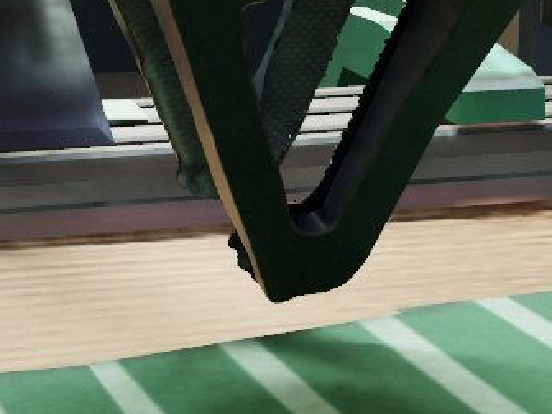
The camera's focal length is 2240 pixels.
which of the spot at column 124, row 124 and the spot at column 125, row 370 does the camera see from farther away
The spot at column 124, row 124
Find the distance between the spot at column 217, row 151 and the spot at column 135, row 340.
8.2cm
Depth estimate for the spot at column 331, row 239, please.
36.6cm
What's the length of the vector from the spot at column 227, row 265 to the spot at column 125, row 370?
9.2cm
Compare the depth of the spot at column 227, row 265 and the spot at column 217, row 151. Which is farther?
The spot at column 227, row 265
Guess how far the spot at column 345, row 189 is from the lens.
36.4cm
Is the spot at column 135, row 340 less than 83cm out from the lens? Answer yes or no.
Yes
